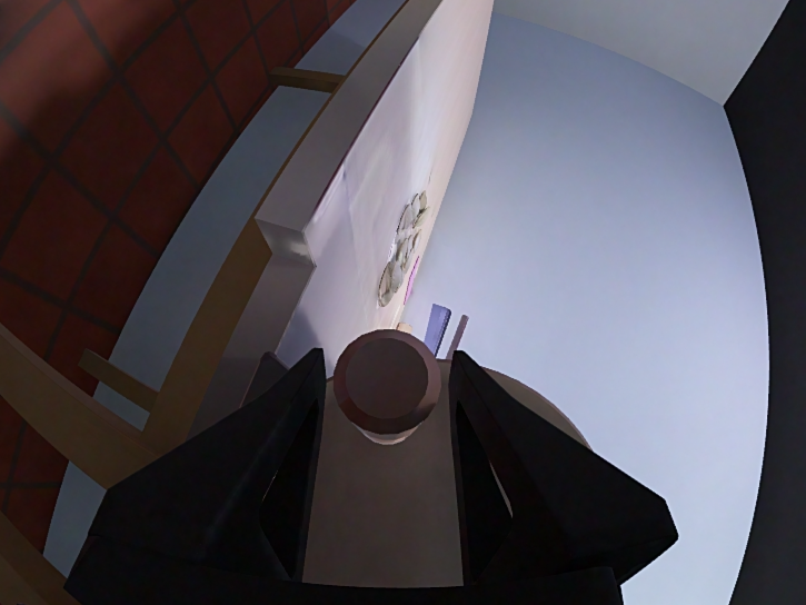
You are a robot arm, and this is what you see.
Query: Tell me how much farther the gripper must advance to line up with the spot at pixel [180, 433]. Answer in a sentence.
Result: To be level with the spot at pixel [180, 433], the gripper must still advance 7.8cm.
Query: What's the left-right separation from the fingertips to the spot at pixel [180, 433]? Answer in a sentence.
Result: Compared with the fingertips, the spot at pixel [180, 433] sits off to the side by 15.6cm left.
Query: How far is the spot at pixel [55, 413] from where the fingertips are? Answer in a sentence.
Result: The distance from the fingertips to the spot at pixel [55, 413] is 32.4cm.
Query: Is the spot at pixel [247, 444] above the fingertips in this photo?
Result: No.
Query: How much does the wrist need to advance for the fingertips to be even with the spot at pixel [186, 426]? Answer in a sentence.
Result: Only counting the approach direction, the spot at pixel [186, 426] is forward of the fingertip plane by 8.3cm.
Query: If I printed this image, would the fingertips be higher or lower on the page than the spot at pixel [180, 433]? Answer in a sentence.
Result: In the image, the fingertips appear higher than the spot at pixel [180, 433].
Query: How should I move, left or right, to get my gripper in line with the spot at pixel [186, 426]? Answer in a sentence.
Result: The spot at pixel [186, 426] lies to the gripper's left.
